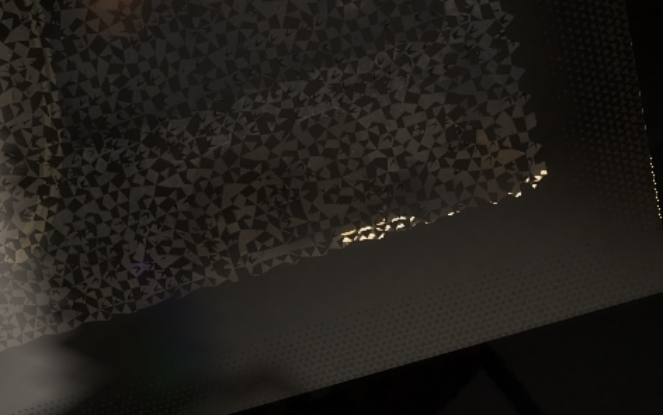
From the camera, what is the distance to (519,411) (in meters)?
0.161

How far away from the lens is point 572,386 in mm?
160

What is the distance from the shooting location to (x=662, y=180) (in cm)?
14.9

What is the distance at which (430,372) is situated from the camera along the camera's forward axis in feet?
0.515
